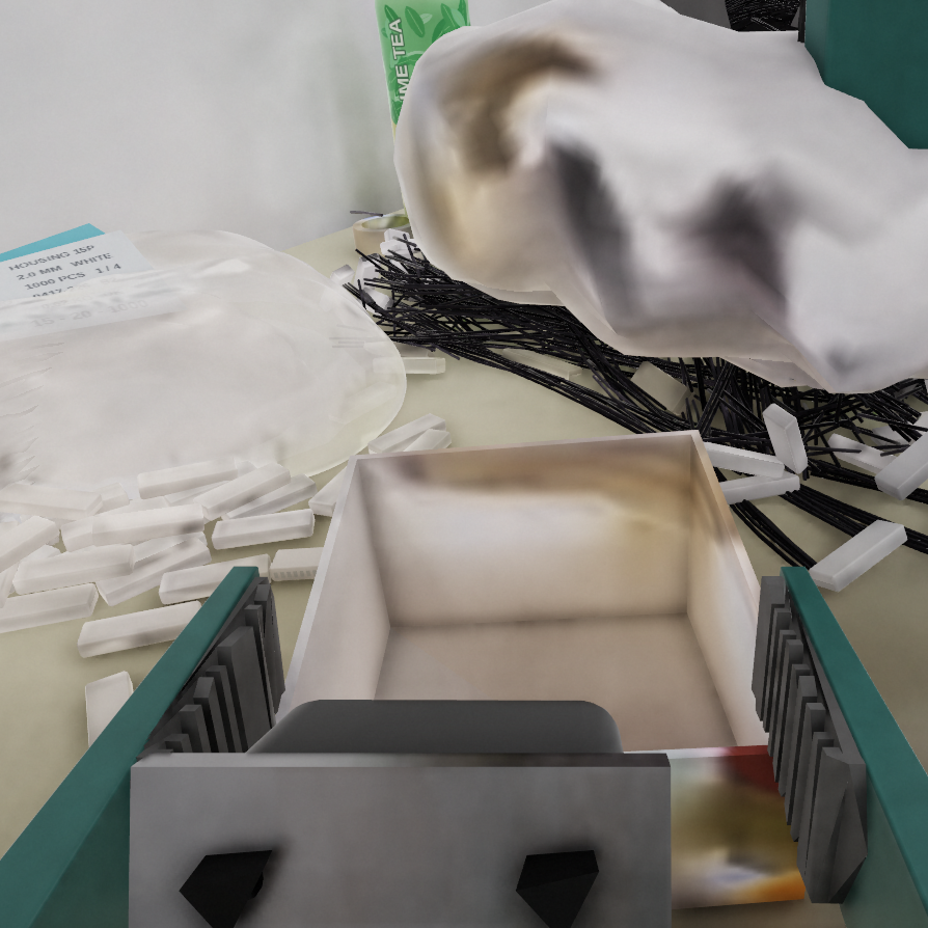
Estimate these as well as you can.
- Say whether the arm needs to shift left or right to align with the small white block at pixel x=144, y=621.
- Left
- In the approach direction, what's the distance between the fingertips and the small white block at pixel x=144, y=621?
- Around 8.8 cm
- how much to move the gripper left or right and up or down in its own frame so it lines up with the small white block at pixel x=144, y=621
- Left 11.5 cm; down 6.0 cm
